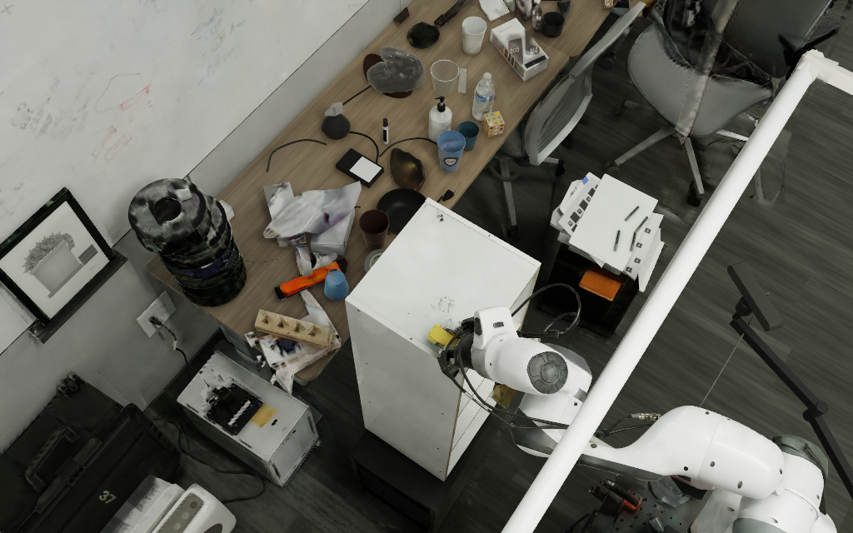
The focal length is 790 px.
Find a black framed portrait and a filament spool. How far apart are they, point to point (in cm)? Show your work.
Black framed portrait: pixel (57, 246), depth: about 202.2 cm
Filament spool: pixel (216, 242), depth: about 210.1 cm
Gap in the image plane: about 38.4 cm
Depth gap = 210.1 - 202.2 = 7.9 cm
Total distance = sqrt(gap in the image plane^2 + depth gap^2) = sqrt(38.4^2 + 7.9^2) = 39.2 cm
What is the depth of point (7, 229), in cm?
187.5
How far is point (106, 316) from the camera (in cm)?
241.7
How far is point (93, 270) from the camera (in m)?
2.184
